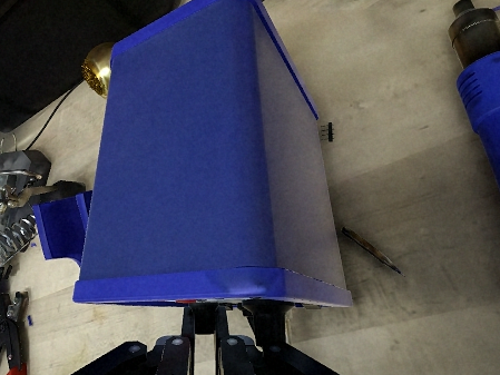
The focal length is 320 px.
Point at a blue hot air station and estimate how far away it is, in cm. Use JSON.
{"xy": [212, 158], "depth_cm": 12.5}
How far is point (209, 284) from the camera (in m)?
0.107
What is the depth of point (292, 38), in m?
0.307
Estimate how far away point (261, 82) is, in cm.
14.3
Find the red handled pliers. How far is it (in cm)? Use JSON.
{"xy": [7, 326], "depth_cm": 36.5}
